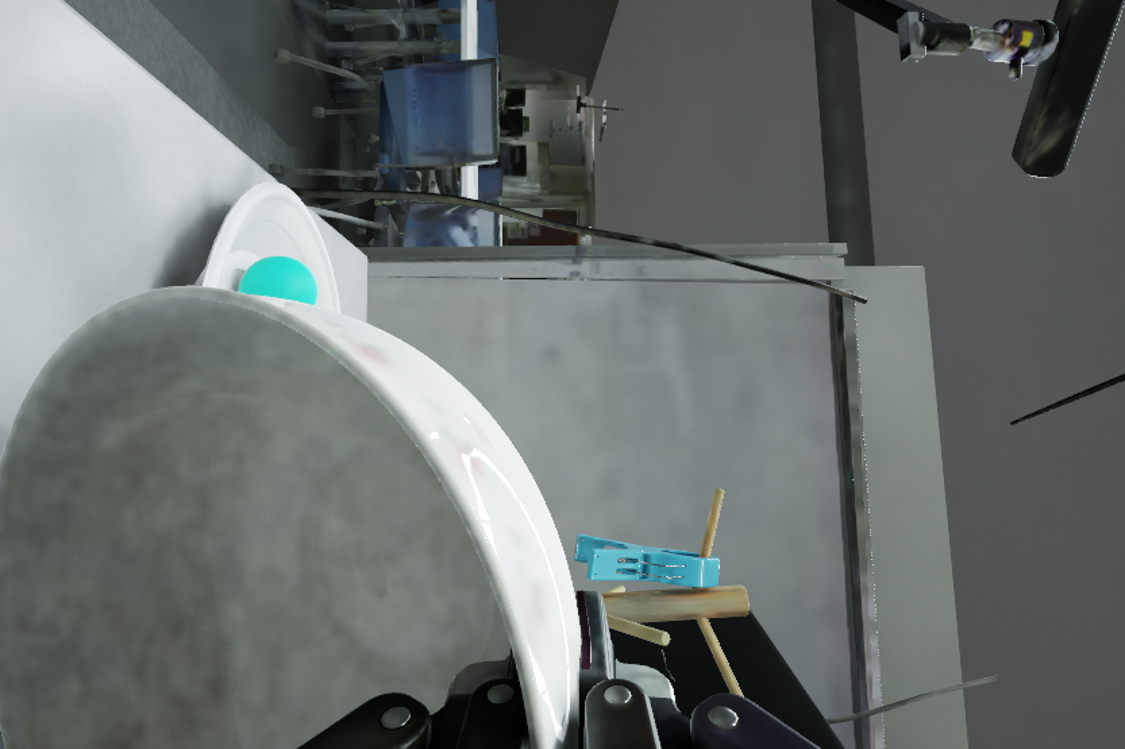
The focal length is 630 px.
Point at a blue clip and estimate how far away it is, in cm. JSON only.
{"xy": [598, 562], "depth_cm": 48.7}
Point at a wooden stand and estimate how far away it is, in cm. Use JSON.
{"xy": [631, 613], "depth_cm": 50.4}
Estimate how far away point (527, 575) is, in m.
0.116
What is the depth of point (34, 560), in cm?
18.2
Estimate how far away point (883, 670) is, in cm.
124.6
